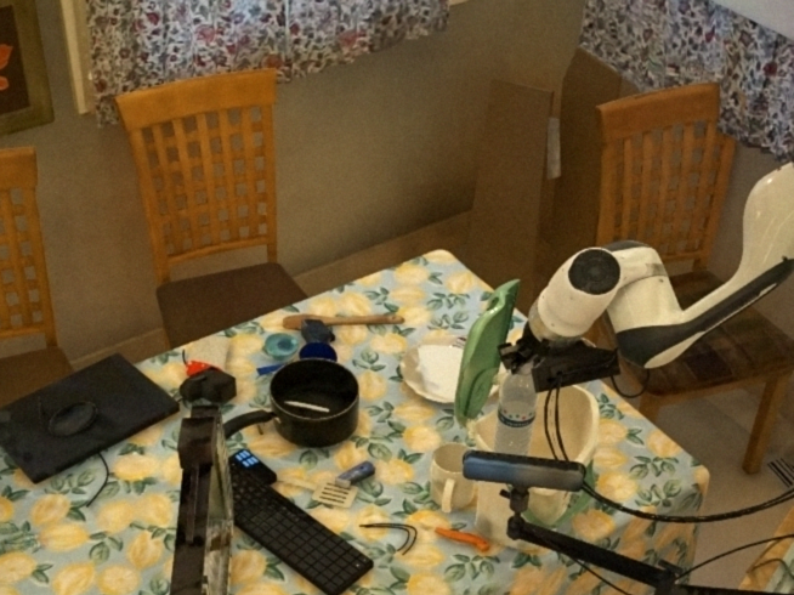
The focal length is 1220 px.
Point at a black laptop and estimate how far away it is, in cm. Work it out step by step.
Position in the image: (18, 432)
Opposite edges: (6, 451), (150, 379)
Span in pixels = √((150 − 6)² + (451 − 379)²) = 161 px
True span ≈ 33.5 cm
Distance = focal length × true span / span in pixels = 1220 × 33.5 / 161 = 253.9 cm
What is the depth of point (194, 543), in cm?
188.1
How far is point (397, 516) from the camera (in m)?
2.30
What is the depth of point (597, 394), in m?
2.54
